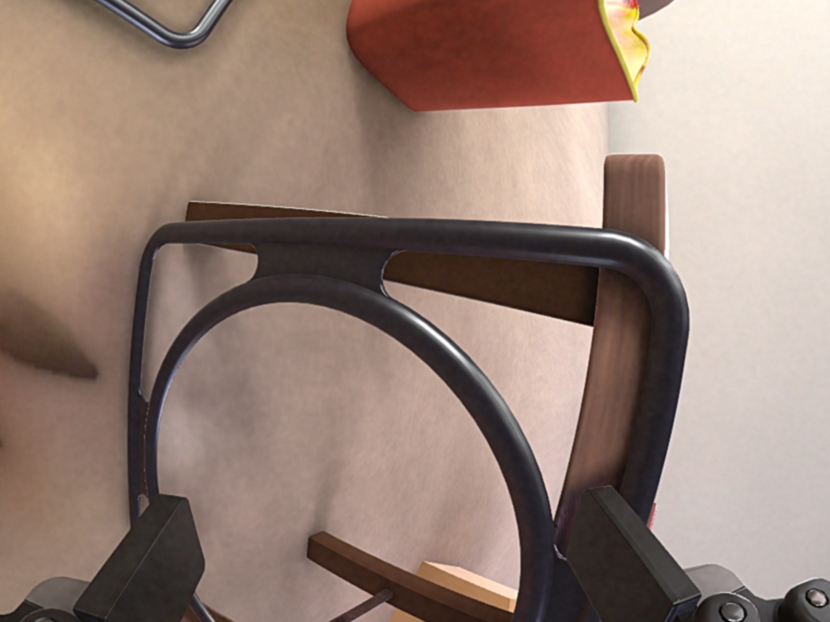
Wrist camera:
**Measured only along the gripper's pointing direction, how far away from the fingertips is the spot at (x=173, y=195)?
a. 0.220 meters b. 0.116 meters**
a. 0.220 meters

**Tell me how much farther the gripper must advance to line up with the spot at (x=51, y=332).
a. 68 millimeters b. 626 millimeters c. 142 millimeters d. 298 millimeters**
c. 142 millimeters

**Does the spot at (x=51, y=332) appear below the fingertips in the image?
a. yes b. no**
b. no

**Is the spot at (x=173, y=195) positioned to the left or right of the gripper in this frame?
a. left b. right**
a. left

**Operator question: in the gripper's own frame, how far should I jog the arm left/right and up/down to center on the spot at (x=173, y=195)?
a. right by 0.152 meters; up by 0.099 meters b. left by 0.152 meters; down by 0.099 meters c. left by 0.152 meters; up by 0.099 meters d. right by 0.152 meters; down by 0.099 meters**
c. left by 0.152 meters; up by 0.099 meters

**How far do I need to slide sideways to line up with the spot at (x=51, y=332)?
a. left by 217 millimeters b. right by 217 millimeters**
a. left by 217 millimeters

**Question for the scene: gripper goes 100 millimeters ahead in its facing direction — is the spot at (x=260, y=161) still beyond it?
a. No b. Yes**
b. Yes

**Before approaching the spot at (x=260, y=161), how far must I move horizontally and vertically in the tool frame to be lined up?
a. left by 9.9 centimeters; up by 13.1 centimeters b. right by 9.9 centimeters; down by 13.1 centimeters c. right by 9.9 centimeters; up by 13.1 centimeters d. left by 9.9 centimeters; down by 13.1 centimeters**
a. left by 9.9 centimeters; up by 13.1 centimeters

